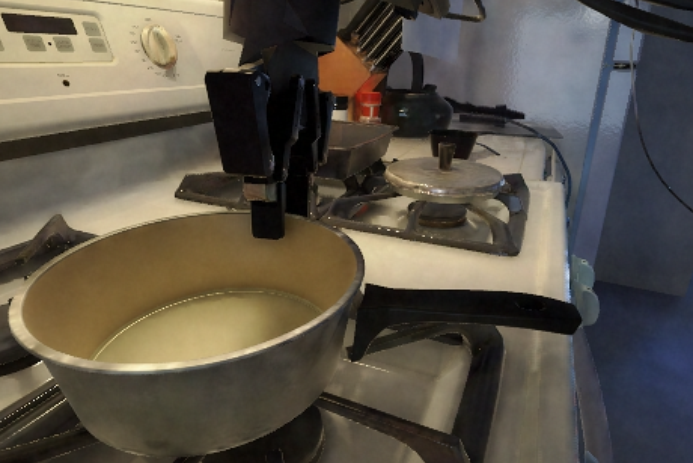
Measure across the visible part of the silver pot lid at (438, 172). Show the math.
True span ≈ 15.5 cm
Edges: (384, 172), (501, 172)
Span in the image = 501 − 384 = 117 px
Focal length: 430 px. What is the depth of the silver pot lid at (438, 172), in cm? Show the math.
Depth = focal length × true span / span in the image = 430 × 15.5 / 117 = 57.0 cm
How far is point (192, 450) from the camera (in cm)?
18.1
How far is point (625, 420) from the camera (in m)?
1.440
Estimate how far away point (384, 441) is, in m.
0.262
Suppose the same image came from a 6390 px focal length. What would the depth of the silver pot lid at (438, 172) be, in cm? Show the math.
Depth = focal length × true span / span in the image = 6390 × 15.5 / 117 = 846.5 cm
